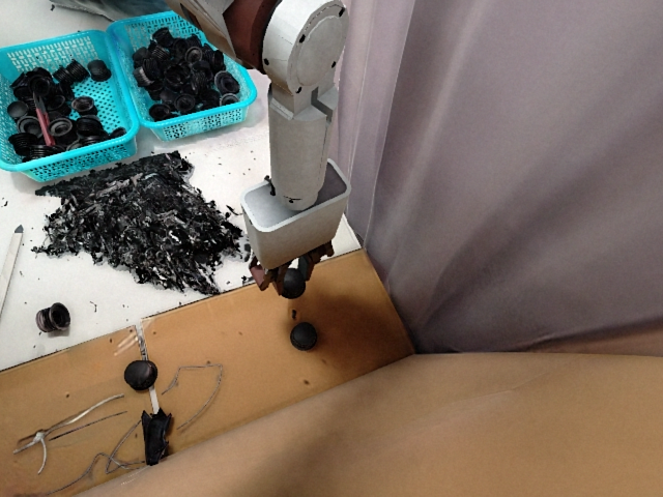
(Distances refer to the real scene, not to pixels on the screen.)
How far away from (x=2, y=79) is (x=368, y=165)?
670 millimetres

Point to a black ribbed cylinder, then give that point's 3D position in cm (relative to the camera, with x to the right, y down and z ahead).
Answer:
(62, 317), at (-37.0, 9.5, 48.0)

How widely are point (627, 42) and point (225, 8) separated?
0.177 meters

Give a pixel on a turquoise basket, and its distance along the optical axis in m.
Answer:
[123,55], 0.669 m

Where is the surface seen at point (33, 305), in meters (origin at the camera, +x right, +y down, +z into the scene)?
(-0.419, 0.081, 0.489)

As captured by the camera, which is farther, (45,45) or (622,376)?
(45,45)

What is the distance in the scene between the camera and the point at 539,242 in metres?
0.268

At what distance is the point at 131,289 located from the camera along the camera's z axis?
0.517 m

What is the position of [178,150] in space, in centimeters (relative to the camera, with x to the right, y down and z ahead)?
(-27.3, -17.4, 63.6)

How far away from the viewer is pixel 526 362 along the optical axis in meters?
0.285

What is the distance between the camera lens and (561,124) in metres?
0.208

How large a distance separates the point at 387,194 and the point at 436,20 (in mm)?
204

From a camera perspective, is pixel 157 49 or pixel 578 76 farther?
pixel 157 49

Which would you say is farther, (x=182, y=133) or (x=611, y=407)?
(x=182, y=133)

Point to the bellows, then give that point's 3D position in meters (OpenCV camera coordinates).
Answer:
(41, 89), at (-0.509, -0.280, 0.612)

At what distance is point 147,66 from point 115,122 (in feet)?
0.377

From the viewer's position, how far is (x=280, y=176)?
0.811 ft

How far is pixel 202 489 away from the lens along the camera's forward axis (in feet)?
0.843

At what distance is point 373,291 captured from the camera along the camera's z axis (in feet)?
1.847

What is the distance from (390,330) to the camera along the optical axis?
21.23 inches
